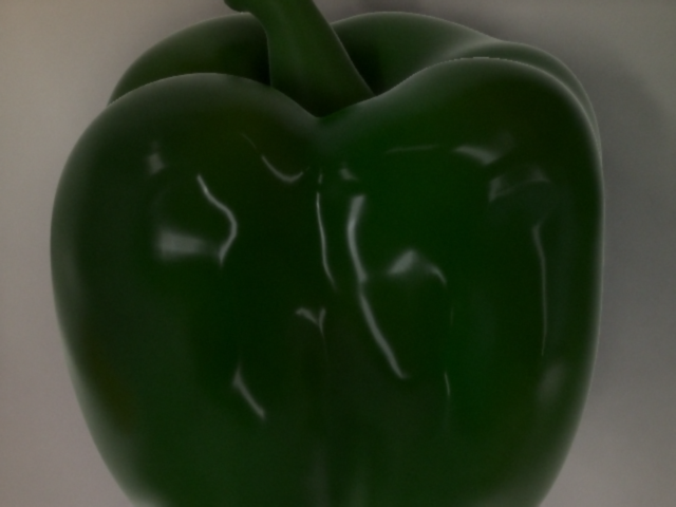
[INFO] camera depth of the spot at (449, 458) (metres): 0.096
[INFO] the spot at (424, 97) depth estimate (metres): 0.088
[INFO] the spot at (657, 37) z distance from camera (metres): 0.148
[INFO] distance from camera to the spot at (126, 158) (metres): 0.086
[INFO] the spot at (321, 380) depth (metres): 0.093
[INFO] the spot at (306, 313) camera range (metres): 0.089
